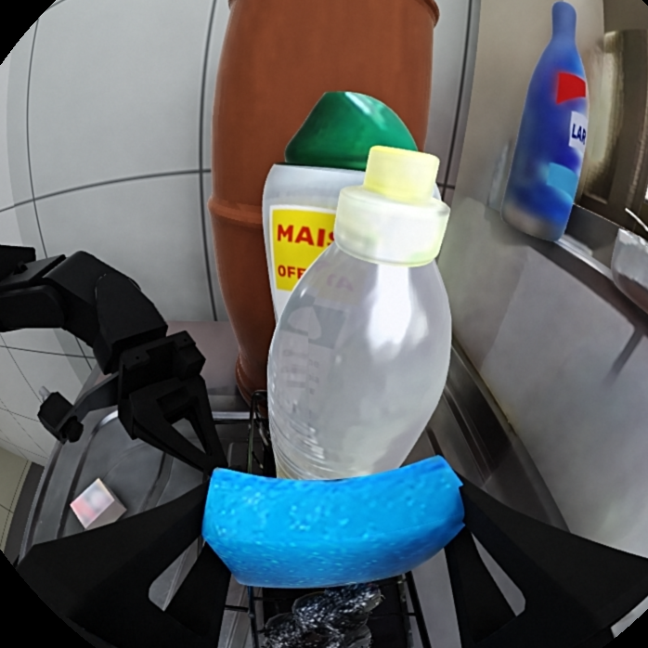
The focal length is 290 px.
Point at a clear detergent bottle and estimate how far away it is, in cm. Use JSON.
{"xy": [359, 338], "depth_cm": 6.0}
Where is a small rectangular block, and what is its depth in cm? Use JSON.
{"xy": [90, 504], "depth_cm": 14.7}
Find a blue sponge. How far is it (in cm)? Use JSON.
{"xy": [404, 522], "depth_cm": 6.0}
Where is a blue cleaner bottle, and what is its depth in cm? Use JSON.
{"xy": [537, 162], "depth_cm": 18.1}
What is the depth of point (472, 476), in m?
0.260
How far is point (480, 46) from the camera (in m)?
0.257
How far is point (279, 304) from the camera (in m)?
0.116
